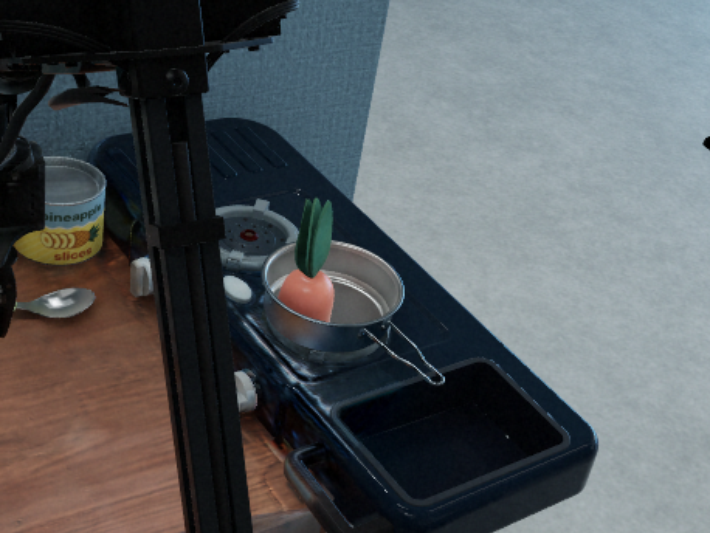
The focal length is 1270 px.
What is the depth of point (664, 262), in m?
2.482
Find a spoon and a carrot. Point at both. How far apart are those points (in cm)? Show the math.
Spoon: pixel (48, 304), depth: about 90.7 cm
Carrot: pixel (310, 253), depth: about 83.6 cm
Difference in the image plane: about 20.0 cm
Depth difference = 90.7 - 83.6 = 7.1 cm
Straight-line distance = sqrt(difference in the image plane^2 + depth difference^2) = sqrt(20.0^2 + 7.1^2) = 21.2 cm
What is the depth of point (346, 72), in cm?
115.7
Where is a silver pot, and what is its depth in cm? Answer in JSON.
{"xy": [354, 319], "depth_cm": 88.8}
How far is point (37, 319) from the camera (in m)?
0.894
